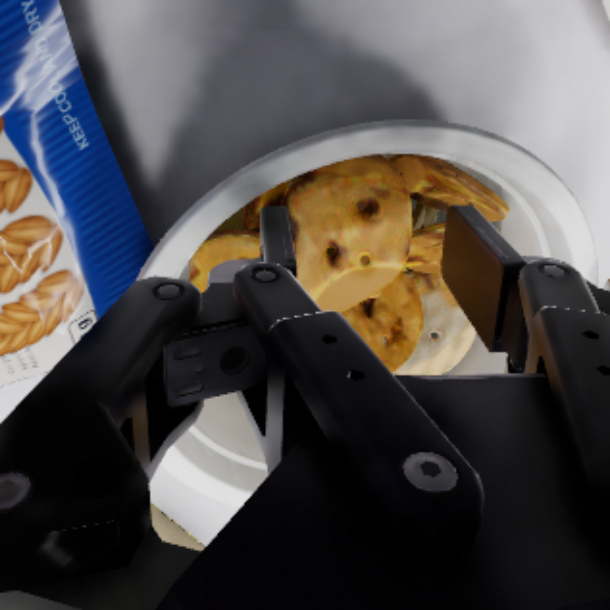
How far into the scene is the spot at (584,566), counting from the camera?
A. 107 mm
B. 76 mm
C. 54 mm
B

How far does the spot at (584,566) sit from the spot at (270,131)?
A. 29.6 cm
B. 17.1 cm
B

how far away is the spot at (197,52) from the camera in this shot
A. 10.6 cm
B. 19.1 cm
B

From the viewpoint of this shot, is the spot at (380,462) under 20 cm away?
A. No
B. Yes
B

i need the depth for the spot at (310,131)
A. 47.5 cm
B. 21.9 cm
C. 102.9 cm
B

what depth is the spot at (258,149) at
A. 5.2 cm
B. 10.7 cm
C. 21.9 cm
C

